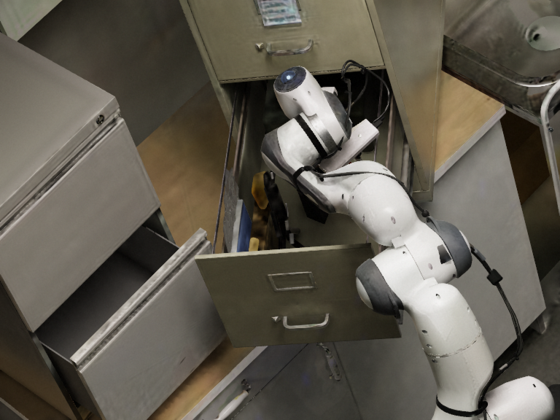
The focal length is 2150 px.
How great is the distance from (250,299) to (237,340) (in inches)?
5.81

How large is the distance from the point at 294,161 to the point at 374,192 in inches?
9.73

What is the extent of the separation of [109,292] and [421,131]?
753 mm

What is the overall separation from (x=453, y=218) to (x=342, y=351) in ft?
1.306

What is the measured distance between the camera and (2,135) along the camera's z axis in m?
4.116

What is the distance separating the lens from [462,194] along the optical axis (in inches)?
191.55

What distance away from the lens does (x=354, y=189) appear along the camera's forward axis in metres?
3.916

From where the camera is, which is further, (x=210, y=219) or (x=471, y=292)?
(x=471, y=292)

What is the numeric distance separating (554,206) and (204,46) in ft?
5.469

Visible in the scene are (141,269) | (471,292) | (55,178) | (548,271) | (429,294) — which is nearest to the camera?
(429,294)

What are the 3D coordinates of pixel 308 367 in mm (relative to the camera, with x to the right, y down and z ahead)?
(63, 346, 4736)

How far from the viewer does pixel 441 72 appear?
488.4 centimetres

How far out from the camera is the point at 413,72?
14.924 ft

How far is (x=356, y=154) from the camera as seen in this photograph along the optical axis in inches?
166.78

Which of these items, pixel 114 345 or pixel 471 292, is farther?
pixel 471 292

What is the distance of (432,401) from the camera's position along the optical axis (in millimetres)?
5186

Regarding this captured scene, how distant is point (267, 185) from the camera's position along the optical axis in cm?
433.5

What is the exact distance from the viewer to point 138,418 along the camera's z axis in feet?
14.384

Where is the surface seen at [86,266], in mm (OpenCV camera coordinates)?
(-384, 112, 4262)

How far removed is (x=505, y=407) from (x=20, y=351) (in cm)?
106.5

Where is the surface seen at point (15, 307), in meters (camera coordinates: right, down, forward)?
(-0.514, 0.189, 4.176)

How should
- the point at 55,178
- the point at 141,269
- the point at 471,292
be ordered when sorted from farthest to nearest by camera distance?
the point at 471,292 → the point at 141,269 → the point at 55,178

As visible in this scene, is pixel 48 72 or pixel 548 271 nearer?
pixel 48 72
